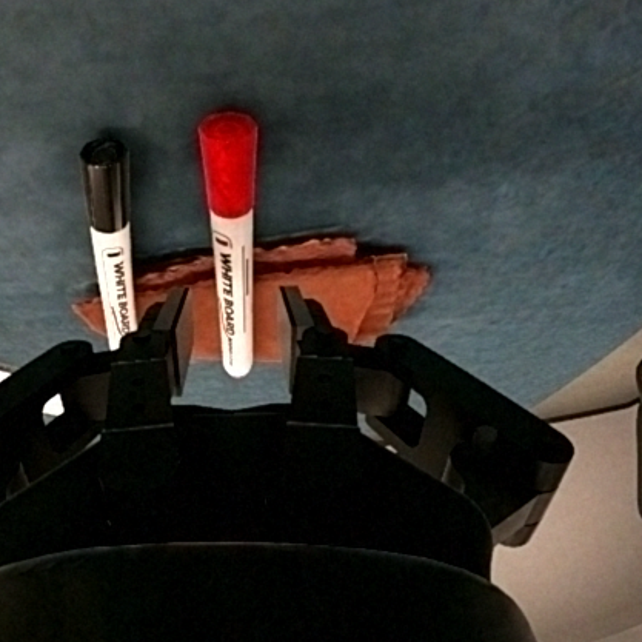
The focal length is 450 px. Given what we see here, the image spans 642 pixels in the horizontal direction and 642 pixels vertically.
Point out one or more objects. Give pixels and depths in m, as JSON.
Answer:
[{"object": "black marker", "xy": [120, 305], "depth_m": 0.180}, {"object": "red marker", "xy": [230, 256], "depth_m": 0.156}]

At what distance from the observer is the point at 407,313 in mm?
267

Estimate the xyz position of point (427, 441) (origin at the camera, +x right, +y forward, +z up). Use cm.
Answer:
(2.5, 10.2, -2.8)

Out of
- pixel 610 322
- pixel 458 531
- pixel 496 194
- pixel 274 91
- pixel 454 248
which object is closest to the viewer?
pixel 458 531

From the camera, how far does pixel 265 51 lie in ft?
0.348

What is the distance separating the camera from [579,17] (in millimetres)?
96

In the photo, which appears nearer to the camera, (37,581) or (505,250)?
(37,581)

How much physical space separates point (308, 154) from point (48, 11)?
0.092 meters

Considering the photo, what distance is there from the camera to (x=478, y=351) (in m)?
0.342

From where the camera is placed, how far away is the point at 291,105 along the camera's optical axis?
12.5cm

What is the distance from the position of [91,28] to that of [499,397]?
13.3cm

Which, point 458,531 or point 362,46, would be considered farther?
point 362,46

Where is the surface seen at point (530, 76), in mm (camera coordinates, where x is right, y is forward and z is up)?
(68, 117, 74)

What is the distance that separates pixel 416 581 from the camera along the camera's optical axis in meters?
0.030

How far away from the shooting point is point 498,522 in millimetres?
71

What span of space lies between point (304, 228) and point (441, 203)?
0.057 meters

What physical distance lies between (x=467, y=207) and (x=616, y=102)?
0.247 ft

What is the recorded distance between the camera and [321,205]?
0.170 m
